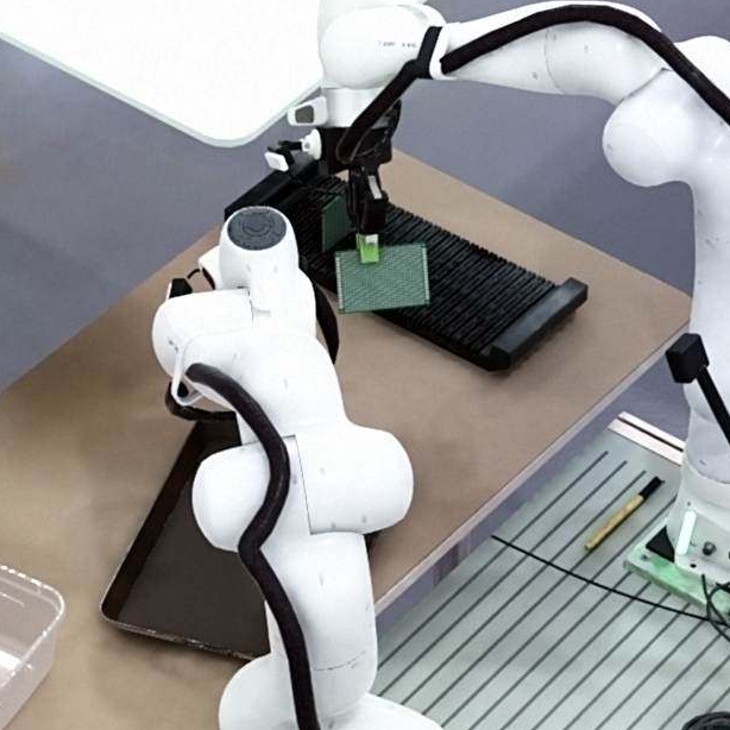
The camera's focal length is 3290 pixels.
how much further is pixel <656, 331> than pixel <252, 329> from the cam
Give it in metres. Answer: 0.87 m
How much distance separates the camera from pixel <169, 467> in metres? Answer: 4.15 m
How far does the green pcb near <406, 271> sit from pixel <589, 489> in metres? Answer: 0.40 m
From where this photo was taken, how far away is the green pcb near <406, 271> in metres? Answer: 4.19 m
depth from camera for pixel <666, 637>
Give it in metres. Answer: 4.13 m
